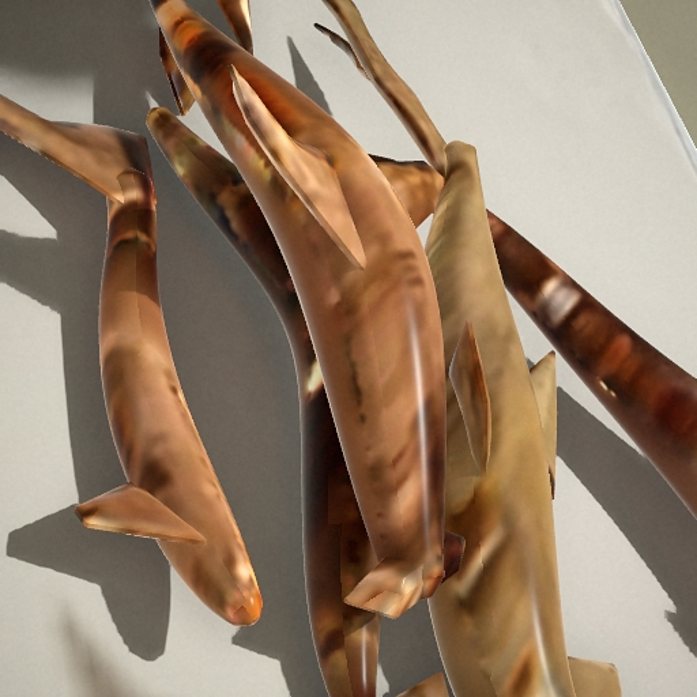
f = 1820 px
What's the straight distance from the orange-brown shark at (372, 281) over to the spot at pixel (681, 385) (centimetres)? A rough figure will do. Answer in JSON.
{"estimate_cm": 11}
Please give distance of the spot at pixel (404, 294) from the spot at pixel (362, 609). Report lengths in centimetres. A rough figure will do. Answer in JSON.
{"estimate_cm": 7}
Give the depth of the orange-brown shark at (372, 281) relative to the camera. Report lengths in centimetres. A rough figure will do. Answer in JSON.
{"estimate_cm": 38}
What depth would a depth sensor at the camera report for the spot at pixel (180, 164) (centimetres)? A rough figure will do. Answer in JSON.
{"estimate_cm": 44}
